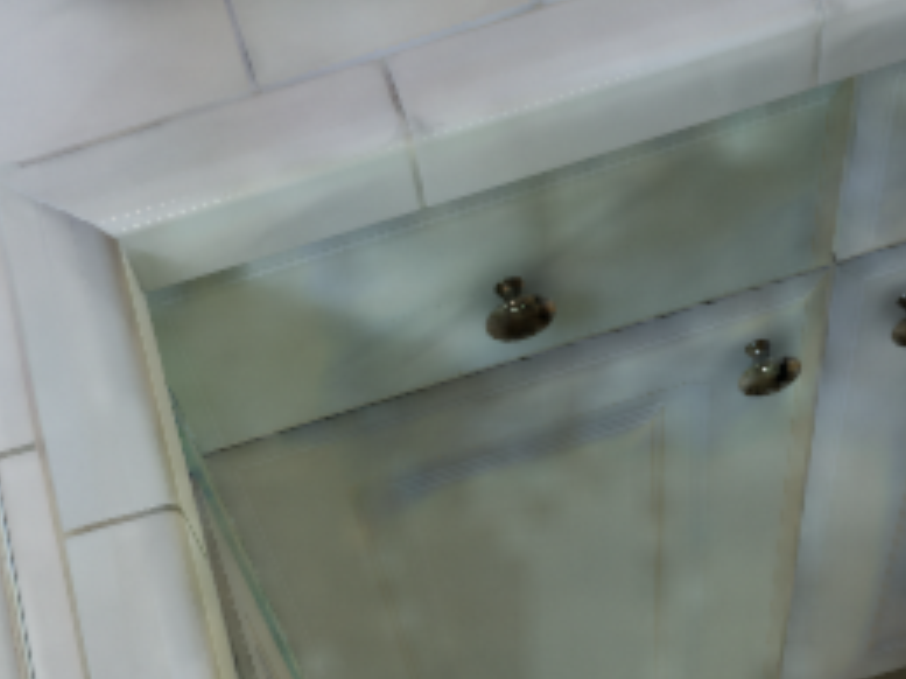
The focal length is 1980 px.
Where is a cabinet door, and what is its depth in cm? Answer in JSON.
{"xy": [508, 519], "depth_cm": 104.6}
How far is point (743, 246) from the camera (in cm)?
86.5
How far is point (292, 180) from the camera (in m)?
0.729
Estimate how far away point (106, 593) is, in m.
0.659
